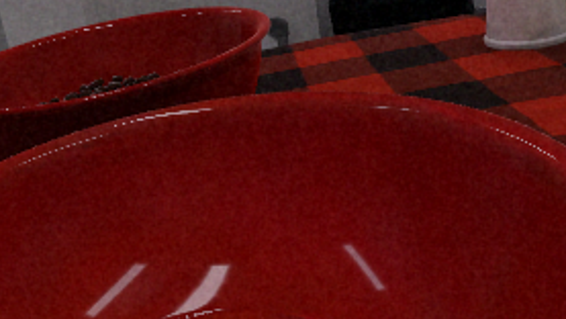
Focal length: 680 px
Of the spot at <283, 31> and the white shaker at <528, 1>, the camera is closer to the white shaker at <528, 1>.
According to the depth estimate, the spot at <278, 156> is 8.5 inches from the camera.
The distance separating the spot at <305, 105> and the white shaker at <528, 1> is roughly 9.0 inches.
